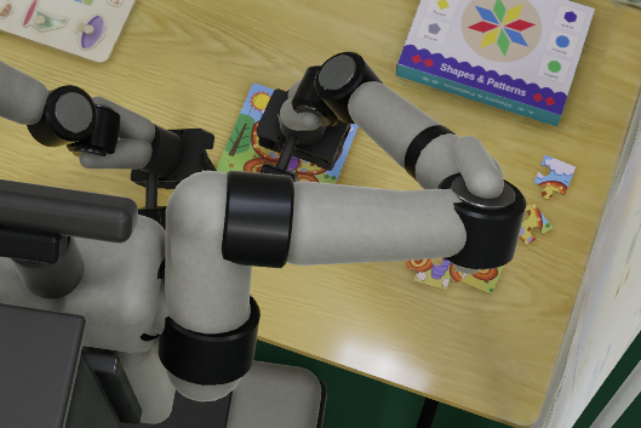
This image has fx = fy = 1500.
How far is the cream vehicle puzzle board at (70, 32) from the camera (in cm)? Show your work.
Real size ≈ 15.2 cm
Endpoints: (3, 32), (120, 32)
Size in the image = 120 - 3 = 117 px
Depth = focal length · real size / size in the image = 1500 · 15.2 / 117 = 194.9 cm
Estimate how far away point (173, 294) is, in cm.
142.1
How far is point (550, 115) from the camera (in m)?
1.933
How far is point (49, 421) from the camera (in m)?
1.301
